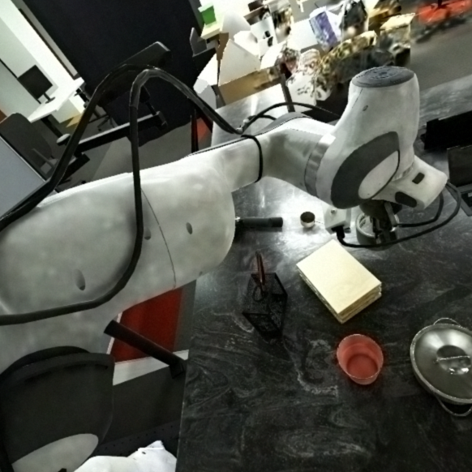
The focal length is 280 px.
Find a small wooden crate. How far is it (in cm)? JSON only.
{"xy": [322, 271], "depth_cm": 63.6}
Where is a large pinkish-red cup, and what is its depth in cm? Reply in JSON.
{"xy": [358, 357], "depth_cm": 55.6}
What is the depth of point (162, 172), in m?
0.231
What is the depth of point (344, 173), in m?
0.325
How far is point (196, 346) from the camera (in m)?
0.694
